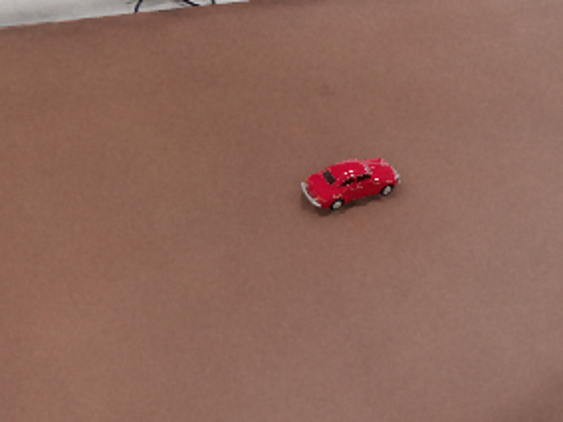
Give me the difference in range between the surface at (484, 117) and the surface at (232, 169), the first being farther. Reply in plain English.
Looks like 12.6 cm.
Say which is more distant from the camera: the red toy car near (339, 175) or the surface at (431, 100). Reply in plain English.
The surface at (431, 100) lies farther out.
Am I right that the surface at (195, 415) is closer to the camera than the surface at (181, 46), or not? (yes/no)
Yes.
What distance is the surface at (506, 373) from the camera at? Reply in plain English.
It's about 58.0 cm away.
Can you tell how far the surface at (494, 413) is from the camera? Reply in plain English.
55.0 cm, roughly.
